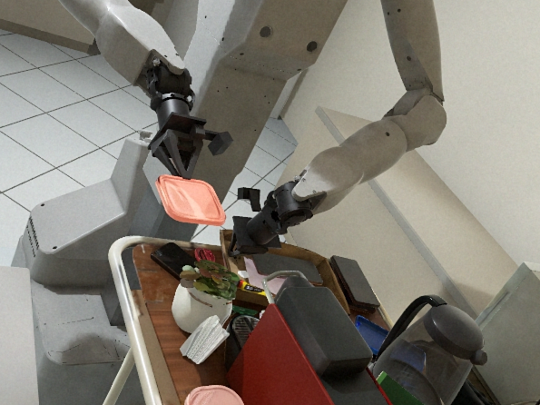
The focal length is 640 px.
Find the real distance, not the image one, between the white plant pot at pixel (202,302) and the white crumpled paper at pixel (210,339).
A: 9 cm
B: 4 cm
C: 13 cm
D: 6 cm
=> D
I'd like the distance from the camera to the white crumpled paper at pixel (210,339).
A: 107 cm
B: 49 cm
C: 233 cm
=> A
Based on this photo, what's the distance between the phone at pixel (365,293) and pixel (57,271)?
A: 49 cm
B: 28 cm
C: 85 cm
=> C
I'm trying to tell which is farther from the camera, the phone at pixel (365,293) or the white plant pot at pixel (202,302).
A: the white plant pot
B: the phone
=> B
Tell me how far into the scene pixel (383,4) sits, measured from the camera.
A: 504 cm
B: 268 cm
C: 142 cm
=> C
